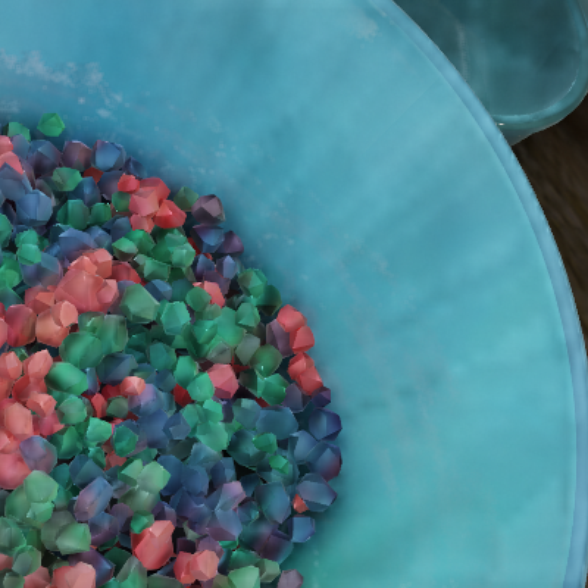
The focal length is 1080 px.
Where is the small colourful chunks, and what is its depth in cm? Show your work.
Pixel: (33, 418)
Opposite edges: (4, 512), (98, 338)
Apparent span = √((98 − 4)² + (512 − 338)²) = 198 px
Physical span ≈ 3.4 cm
Distance from the camera = focal length × physical span ÷ apparent span = 1080 × 3.4 ÷ 198 = 18.5 cm
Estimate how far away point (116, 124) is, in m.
0.21
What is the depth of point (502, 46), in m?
0.25
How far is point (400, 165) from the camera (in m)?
0.18
